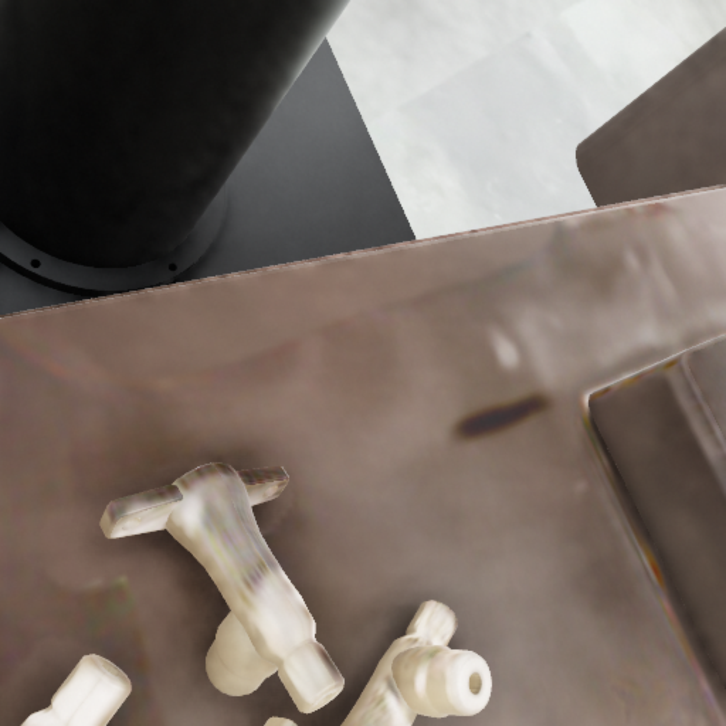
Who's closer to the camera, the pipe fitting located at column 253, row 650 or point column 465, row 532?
pipe fitting located at column 253, row 650
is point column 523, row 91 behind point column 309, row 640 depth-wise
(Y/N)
Y
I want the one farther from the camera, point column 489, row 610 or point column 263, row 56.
point column 263, row 56
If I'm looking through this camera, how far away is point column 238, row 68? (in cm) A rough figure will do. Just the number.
42
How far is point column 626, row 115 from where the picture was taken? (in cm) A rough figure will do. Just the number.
39
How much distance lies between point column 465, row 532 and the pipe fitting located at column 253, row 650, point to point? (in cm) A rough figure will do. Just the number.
6
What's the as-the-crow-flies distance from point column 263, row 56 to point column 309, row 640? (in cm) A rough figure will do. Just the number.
35
